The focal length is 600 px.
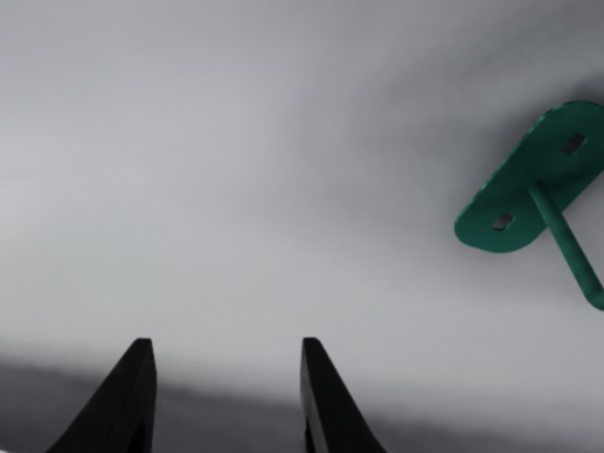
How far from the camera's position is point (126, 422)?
0.325 feet

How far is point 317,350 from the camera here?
0.116 metres

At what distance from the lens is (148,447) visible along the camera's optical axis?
0.387ft

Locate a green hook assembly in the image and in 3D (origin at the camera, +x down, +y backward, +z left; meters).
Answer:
[548,173], at (-0.012, -0.145, -0.057)

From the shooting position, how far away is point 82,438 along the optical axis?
0.288ft

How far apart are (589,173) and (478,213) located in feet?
0.086

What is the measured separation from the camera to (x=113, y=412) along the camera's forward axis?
94 millimetres

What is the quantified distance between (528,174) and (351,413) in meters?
0.078

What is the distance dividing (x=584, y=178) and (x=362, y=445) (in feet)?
0.302

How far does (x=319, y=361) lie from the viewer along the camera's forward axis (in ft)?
0.368

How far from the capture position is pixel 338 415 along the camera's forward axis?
0.316ft

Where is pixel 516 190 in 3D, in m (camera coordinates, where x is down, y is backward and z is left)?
(-0.008, -0.148, -0.051)

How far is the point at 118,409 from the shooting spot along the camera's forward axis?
3.75 inches

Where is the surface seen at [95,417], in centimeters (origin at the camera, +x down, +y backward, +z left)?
(3.0, -9.3, 3.3)
